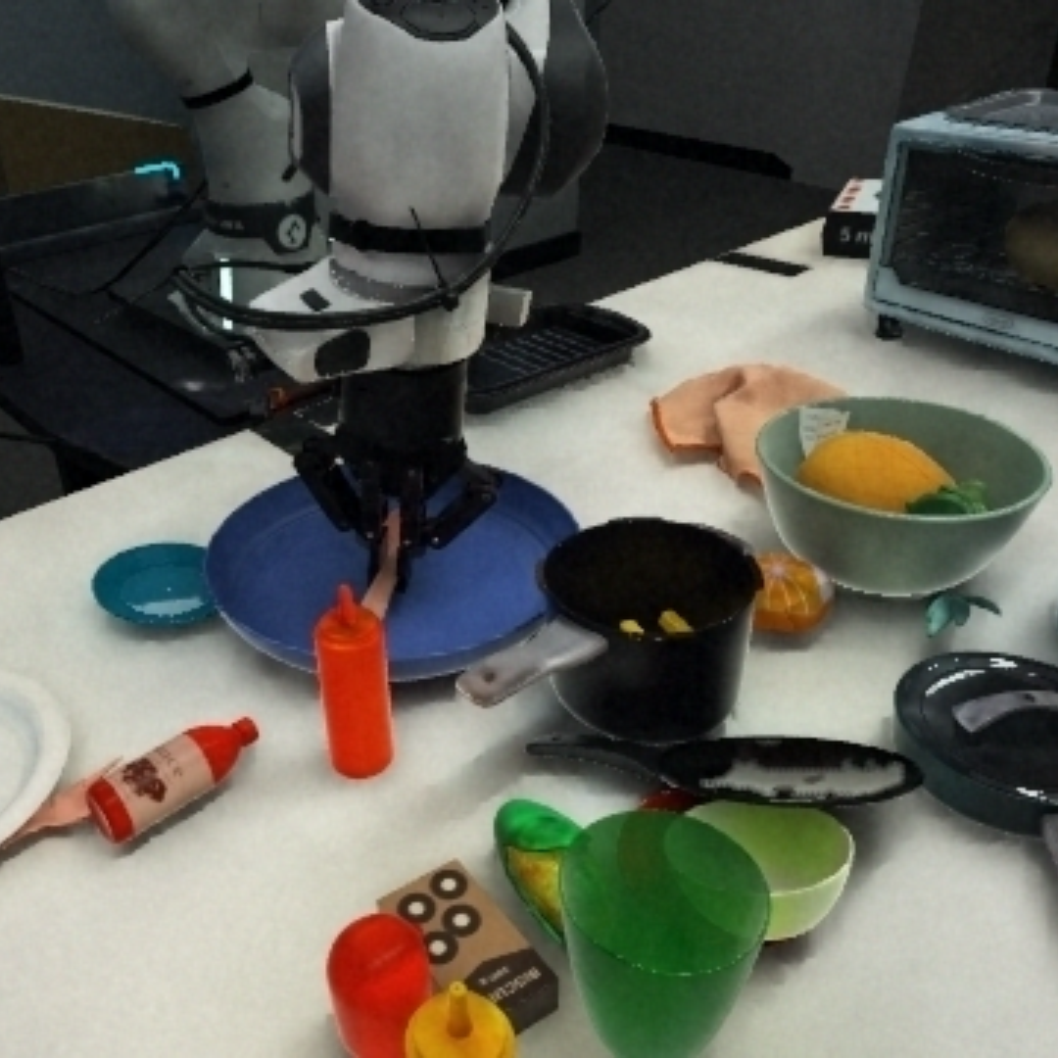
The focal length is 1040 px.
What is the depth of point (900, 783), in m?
0.47
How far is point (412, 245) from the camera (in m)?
0.52
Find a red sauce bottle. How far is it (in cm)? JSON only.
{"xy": [351, 653], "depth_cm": 51.2}
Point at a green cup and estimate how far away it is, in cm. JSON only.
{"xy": [645, 936], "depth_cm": 44.4}
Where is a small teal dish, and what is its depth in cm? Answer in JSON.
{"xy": [151, 583], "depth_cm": 71.7}
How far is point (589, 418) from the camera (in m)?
0.92
